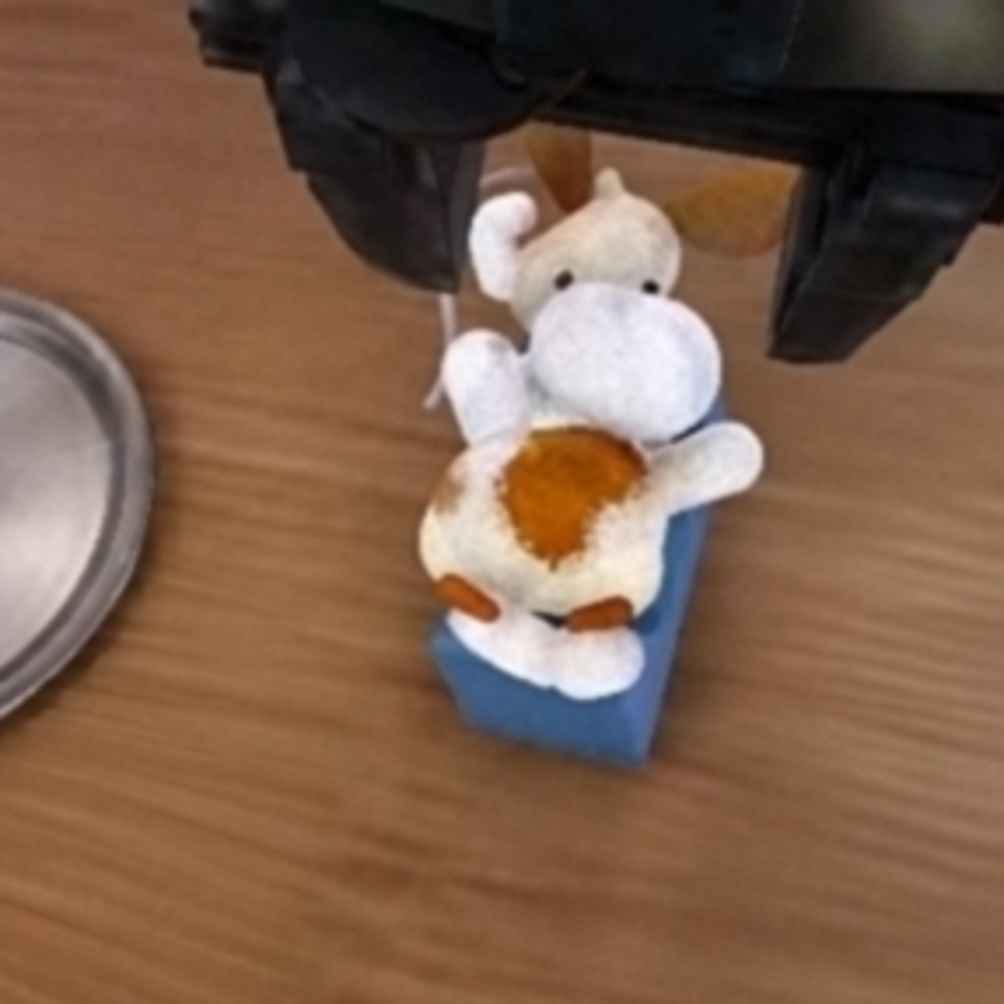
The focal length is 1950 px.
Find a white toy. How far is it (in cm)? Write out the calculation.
Location: (592, 295)
Endpoints: (552, 685), (631, 196)
Span in the image = √((631 − 552)² + (685 − 196)²) = 495 px
True span ≈ 7.5 cm
Depth = focal length × true span ÷ span in the image = 1950 × 7.5 ÷ 495 = 29.5 cm
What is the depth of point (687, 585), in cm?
31.2
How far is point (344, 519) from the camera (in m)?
0.333
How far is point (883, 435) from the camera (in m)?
0.321
